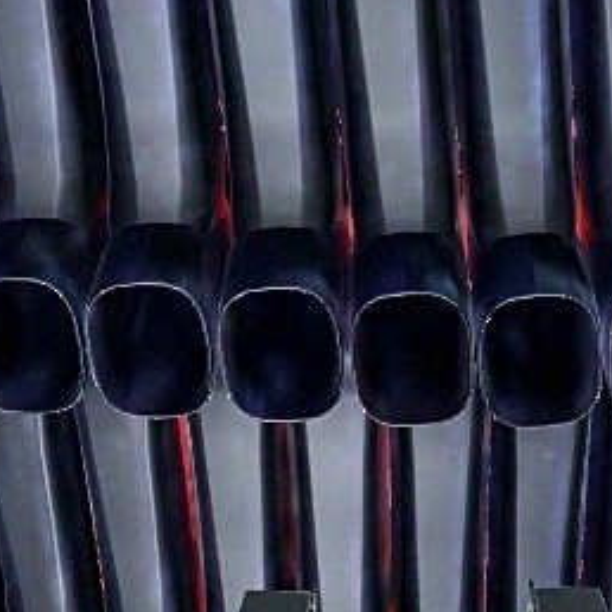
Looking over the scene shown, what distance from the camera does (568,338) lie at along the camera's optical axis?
0.29 metres

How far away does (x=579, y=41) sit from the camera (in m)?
0.27

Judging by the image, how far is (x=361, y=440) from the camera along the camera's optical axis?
12.77 inches

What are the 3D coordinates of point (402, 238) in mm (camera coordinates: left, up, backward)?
(-20, 14, -278)

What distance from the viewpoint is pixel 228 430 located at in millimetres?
326

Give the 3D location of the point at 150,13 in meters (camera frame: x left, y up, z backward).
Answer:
(0.030, 0.058, -0.271)

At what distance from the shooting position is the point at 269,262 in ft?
0.89

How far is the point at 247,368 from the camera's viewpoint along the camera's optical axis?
0.29m

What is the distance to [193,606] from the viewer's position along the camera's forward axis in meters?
0.37

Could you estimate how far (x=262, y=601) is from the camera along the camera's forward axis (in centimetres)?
16.4

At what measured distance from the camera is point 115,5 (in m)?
0.27

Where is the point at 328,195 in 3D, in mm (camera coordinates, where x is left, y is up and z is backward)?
(-5, 23, -285)
